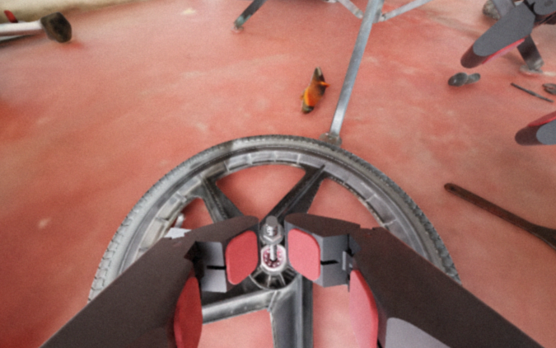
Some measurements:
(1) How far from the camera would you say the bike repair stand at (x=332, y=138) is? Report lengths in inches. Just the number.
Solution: 17.3
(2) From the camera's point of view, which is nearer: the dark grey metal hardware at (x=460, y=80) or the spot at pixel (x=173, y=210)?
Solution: spot at pixel (x=173, y=210)
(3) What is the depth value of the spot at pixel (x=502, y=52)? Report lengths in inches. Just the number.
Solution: 10.0
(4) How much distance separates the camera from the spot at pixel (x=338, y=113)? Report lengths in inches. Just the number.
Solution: 17.1
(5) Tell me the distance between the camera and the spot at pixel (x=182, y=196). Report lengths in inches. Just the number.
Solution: 13.0
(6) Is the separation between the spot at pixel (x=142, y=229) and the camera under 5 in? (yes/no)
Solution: no
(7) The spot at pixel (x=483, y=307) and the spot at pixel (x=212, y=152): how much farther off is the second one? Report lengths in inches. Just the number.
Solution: 11.8
